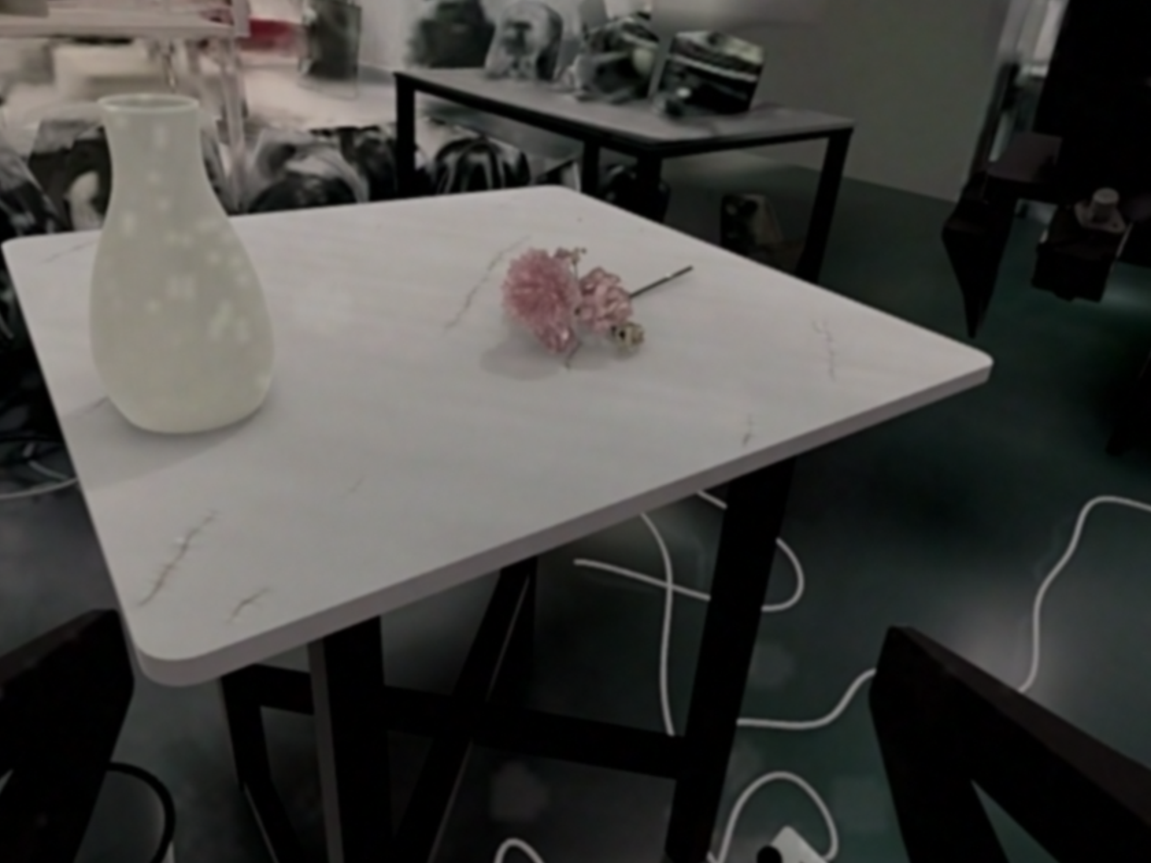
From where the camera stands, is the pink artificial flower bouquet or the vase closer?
The vase
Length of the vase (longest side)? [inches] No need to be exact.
8 inches
